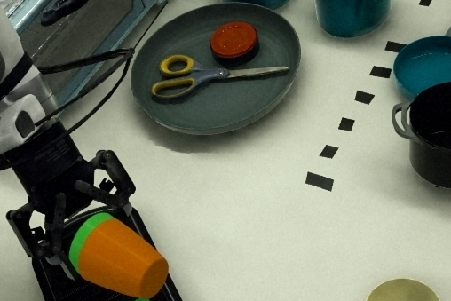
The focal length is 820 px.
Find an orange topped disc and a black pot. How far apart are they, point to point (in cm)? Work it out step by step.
Orange topped disc: at (228, 36), depth ≈ 121.3 cm
Black pot: at (447, 115), depth ≈ 102.9 cm
Difference in the image plane ≈ 29.2 cm
Depth difference = 121.3 - 102.9 = 18.4 cm
Total distance = √(difference in the image plane² + depth difference²) = √(29.2² + 18.4²) = 34.5 cm
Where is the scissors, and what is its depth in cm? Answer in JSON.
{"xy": [196, 74], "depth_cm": 120.2}
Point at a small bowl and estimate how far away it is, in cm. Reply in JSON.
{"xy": [399, 299], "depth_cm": 92.1}
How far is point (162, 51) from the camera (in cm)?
125.8
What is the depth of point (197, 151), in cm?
113.9
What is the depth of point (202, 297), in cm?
100.2
